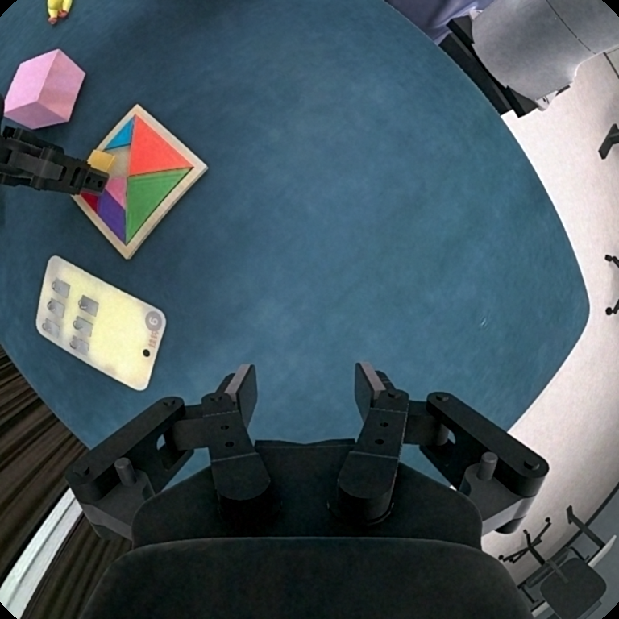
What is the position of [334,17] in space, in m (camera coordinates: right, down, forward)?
(0.030, -0.351, 0.227)

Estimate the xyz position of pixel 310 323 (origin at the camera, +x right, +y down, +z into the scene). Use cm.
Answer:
(0.1, 1.4, 28.9)

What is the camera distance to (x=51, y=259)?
23.9 centimetres

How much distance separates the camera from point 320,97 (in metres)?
0.249

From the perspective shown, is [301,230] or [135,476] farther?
[301,230]

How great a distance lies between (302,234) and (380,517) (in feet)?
0.824

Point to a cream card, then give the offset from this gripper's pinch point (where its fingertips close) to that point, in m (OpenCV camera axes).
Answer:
(114, 326), offset (-0.203, -0.021, 0.112)

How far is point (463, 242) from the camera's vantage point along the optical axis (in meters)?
0.293

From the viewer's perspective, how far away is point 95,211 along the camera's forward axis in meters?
0.234

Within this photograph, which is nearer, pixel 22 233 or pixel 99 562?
pixel 22 233

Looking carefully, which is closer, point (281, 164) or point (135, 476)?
point (135, 476)

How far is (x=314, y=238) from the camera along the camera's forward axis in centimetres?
27.5

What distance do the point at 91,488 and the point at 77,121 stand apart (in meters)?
0.377

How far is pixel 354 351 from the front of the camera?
0.299 meters

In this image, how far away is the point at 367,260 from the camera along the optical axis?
0.284 m

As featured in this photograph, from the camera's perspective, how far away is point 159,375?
0.279 m

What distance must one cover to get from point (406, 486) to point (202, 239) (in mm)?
262

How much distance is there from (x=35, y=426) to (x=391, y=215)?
0.833 meters
